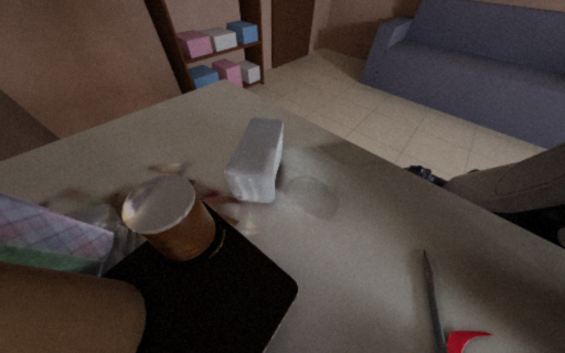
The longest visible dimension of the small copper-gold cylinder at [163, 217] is 71 mm.
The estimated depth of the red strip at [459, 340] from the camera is 179 mm.
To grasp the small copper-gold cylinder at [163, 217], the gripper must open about 44 mm.
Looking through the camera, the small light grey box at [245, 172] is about 225 mm away.
